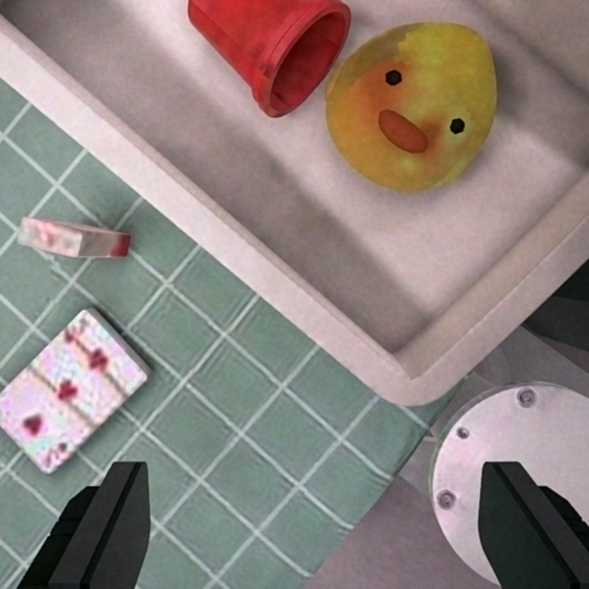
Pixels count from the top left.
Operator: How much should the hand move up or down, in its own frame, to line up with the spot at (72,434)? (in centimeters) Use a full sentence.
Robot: The up/down move of the end effector in its own frame that lines it up with the spot at (72,434) is 9.3 centimeters down.
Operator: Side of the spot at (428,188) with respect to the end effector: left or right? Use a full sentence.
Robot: Horizontally, the spot at (428,188) is offset from the gripper to the right.
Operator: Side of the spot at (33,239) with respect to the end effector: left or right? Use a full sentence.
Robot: Horizontally, the spot at (33,239) is offset from the gripper to the left.
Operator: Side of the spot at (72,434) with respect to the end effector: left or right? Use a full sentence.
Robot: Horizontally, the spot at (72,434) is offset from the gripper to the left.
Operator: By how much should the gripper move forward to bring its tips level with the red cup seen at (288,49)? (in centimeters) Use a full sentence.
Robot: Ignoring sideways offset, the red cup seen at (288,49) is ahead of the fingertips along the gripper's pointing direction by 0.5 centimeters.
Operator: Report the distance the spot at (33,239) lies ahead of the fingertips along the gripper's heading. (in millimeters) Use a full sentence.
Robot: Ignoring sideways offset, the spot at (33,239) is ahead of the fingertips along the gripper's pointing direction by 155 millimeters.
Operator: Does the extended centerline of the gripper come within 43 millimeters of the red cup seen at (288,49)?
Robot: No.
